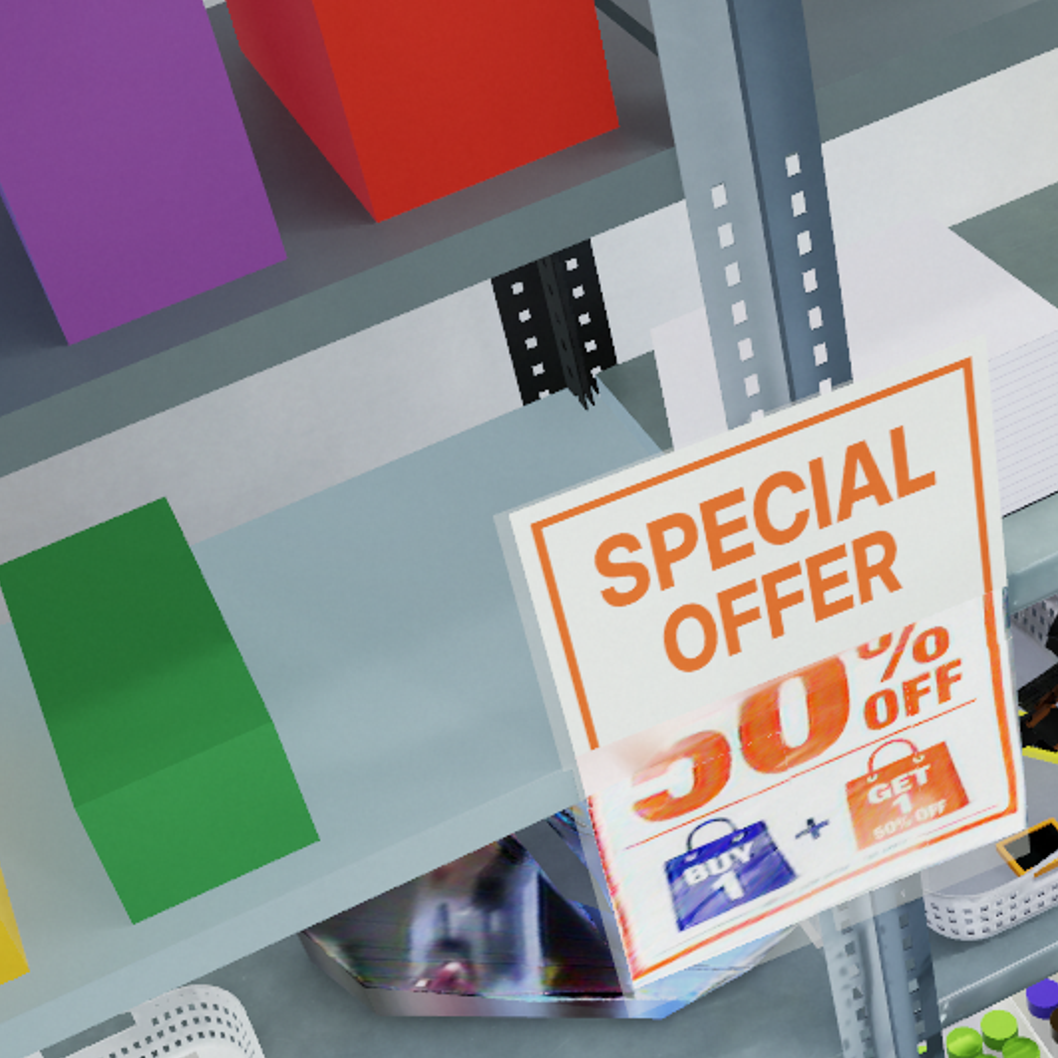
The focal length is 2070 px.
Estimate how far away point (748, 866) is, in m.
1.39
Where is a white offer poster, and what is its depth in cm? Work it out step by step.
Position in the image: (748, 768)
Endpoints: (562, 766), (1008, 597)
Size in pixels = √((1008 − 562)² + (766 − 597)²) = 477 px
Real size ≈ 30.5 cm
Depth = focal length × real size / size in pixels = 2070 × 30.5 / 477 = 132.4 cm
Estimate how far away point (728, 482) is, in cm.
119.7
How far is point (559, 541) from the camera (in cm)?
118.2
